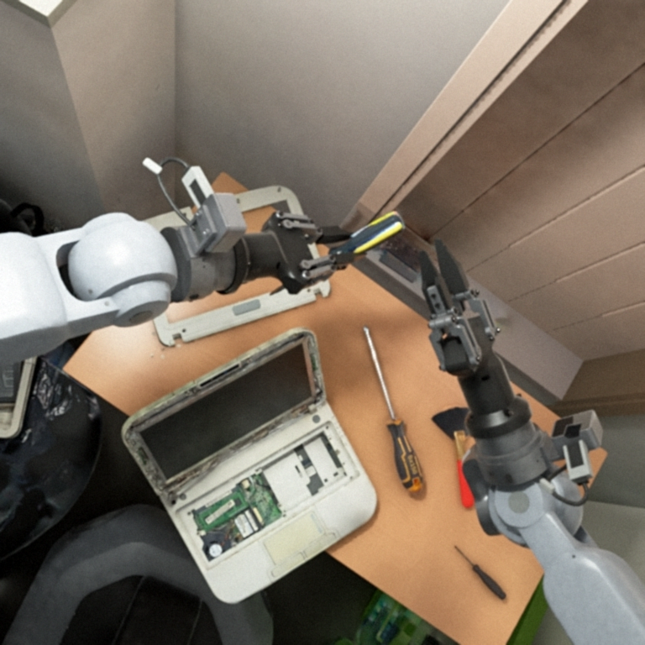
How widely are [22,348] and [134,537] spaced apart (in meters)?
0.967

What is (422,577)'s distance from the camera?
3.323 ft

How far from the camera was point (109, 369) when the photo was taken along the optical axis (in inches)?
38.24

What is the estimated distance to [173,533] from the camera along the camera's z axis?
1.485 metres

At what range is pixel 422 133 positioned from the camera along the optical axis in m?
0.789

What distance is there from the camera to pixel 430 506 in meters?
1.033

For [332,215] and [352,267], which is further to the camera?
[332,215]

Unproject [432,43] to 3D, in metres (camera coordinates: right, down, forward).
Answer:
(0.107, -0.269, 0.667)

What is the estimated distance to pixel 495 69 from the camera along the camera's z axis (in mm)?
638

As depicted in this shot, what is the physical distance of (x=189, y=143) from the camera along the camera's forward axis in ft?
4.073

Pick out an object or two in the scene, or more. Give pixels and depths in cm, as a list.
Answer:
- white laptop [231, 507]: 95.3 cm
- laptop screen [217, 423]: 88.2 cm
- small black screwdriver [485, 579]: 101.9 cm

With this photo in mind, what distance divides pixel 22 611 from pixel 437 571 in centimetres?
90.7

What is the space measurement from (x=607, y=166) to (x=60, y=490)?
3.463 feet

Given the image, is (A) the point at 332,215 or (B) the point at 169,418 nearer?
(B) the point at 169,418

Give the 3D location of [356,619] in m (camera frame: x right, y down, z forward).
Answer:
(0.087, 0.757, 1.763)

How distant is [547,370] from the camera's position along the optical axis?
1.232 meters

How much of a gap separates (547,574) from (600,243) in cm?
45.8

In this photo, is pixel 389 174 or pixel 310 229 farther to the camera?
pixel 389 174
